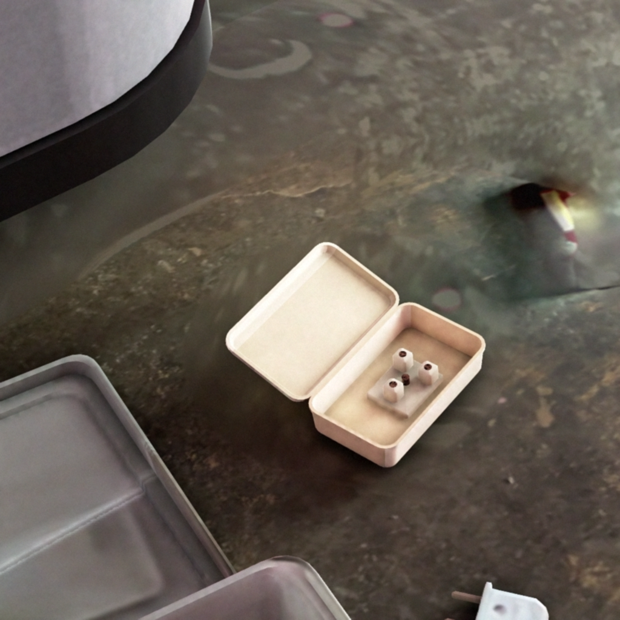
Could you check if the beige hinged box @ 354,383 is closer to the camera than 240 cm?

yes

Could you tell me how far apart the spot at 75,538 and the beige hinged box @ 354,383 really are? (Unit: cm)

19 cm

What's the camera's distance to the spot at 57,107? (Unit: cm)

114 cm

Find the depth of the spot at 360,401. (Unit: cm)

111 cm

What is the distance between the camera and the spot at 231,572? (Unit: cm)

103 cm

